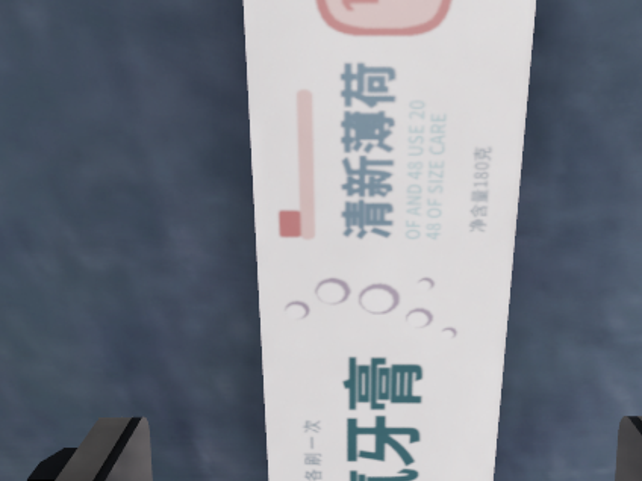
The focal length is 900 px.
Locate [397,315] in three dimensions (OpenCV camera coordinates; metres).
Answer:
(0.018, 0.017, 0.209)

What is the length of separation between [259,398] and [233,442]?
19mm

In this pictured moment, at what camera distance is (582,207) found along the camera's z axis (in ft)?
0.79

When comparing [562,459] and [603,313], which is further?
[562,459]

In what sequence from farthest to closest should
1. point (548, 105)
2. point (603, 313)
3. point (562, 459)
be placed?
point (562, 459)
point (603, 313)
point (548, 105)

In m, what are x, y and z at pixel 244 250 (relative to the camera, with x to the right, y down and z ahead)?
(-0.021, 0.003, 0.252)

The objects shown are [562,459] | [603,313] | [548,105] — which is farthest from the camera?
[562,459]

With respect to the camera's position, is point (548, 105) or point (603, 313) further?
point (603, 313)

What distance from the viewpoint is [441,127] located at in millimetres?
189

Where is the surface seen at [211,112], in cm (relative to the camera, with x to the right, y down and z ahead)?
(-2.8, -3.3, 23.5)

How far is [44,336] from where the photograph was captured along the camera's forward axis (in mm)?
267

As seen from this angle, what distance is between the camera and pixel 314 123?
0.621 feet

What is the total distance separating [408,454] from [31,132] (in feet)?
0.42

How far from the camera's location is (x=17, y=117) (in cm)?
23.7

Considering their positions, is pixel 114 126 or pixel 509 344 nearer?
pixel 114 126

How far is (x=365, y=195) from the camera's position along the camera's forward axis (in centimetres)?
19.6

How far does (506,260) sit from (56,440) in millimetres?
159

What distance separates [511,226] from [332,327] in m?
0.05

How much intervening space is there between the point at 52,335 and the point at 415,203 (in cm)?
12.6

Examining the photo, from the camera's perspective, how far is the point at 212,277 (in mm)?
256

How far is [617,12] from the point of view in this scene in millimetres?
219

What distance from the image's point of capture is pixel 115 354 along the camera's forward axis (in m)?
0.27

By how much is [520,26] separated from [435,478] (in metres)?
0.12
